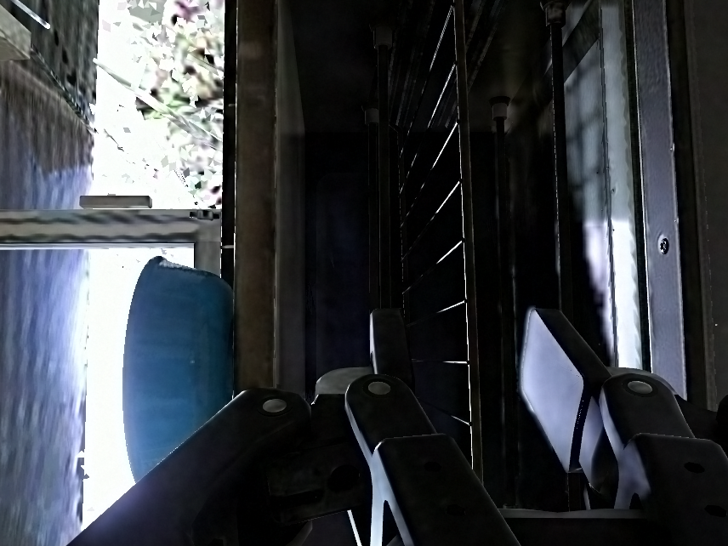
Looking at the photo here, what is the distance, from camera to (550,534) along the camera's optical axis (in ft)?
0.29

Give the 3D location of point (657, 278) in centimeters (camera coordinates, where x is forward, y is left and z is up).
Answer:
(29.9, -12.6, -0.3)

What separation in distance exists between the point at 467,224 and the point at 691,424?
0.19 m

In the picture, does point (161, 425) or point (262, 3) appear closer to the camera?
point (161, 425)

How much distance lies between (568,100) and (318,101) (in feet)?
0.65

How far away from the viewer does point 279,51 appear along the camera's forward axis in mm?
330

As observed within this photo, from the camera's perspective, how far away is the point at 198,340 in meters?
0.28

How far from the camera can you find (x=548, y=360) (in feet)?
0.49

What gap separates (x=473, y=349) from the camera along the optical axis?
297mm

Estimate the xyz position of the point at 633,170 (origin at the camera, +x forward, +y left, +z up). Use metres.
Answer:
(0.322, -0.123, 0.046)

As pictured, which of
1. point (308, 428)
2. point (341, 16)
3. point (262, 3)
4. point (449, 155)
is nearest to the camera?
point (308, 428)

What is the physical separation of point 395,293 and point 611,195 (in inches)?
10.41

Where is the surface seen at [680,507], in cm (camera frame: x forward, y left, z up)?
(8.5, -3.9, -2.9)

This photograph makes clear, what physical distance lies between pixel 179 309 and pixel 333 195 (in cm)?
32.9

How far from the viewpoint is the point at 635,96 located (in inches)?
12.90

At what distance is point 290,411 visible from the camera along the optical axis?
11.2cm

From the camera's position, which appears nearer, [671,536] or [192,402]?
[671,536]

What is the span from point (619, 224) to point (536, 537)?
0.27m

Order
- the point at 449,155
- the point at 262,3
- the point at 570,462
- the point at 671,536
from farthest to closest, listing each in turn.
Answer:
the point at 449,155 → the point at 262,3 → the point at 570,462 → the point at 671,536

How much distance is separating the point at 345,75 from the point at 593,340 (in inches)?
10.03

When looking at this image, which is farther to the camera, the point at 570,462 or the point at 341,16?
the point at 341,16

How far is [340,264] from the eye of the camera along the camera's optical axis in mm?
589

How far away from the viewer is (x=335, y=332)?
0.58 metres
